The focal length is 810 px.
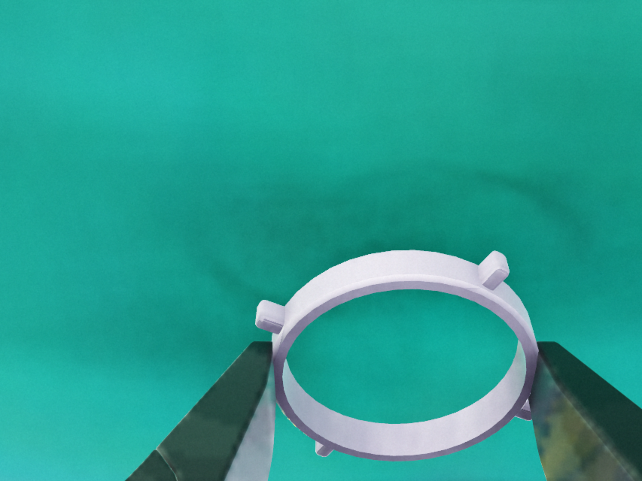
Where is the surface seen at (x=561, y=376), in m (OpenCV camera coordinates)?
(0.037, 0.021, 0.124)

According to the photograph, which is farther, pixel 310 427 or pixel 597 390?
pixel 310 427

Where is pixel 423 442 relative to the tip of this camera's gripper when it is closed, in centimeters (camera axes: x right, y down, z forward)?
(0.4, 1.8, 1.1)

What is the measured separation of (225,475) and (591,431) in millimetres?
51

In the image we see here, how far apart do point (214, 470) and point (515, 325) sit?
5.5cm

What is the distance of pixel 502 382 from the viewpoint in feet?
0.48

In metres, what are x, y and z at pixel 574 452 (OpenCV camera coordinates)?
(0.037, 0.031, 0.118)

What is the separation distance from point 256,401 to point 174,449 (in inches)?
0.63

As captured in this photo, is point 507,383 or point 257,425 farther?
point 507,383

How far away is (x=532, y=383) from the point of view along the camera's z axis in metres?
0.14

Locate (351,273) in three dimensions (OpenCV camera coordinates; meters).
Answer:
(0.005, 0.005, 0.128)

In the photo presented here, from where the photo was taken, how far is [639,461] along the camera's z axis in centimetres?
10.2

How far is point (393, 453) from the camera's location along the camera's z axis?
5.95 inches

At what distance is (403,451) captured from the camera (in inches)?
5.96

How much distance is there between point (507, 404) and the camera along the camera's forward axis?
0.14m

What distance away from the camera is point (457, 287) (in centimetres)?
12.5

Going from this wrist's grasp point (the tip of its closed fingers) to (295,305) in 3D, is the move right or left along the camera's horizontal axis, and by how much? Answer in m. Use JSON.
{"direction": "left", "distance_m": 0.020}

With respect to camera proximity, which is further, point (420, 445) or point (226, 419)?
point (420, 445)

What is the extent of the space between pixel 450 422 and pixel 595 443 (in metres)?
0.05

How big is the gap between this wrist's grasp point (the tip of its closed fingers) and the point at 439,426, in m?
0.02

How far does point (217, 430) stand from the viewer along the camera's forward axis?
11.0 cm

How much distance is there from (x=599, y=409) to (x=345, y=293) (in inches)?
1.61

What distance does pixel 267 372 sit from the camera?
12.7 centimetres
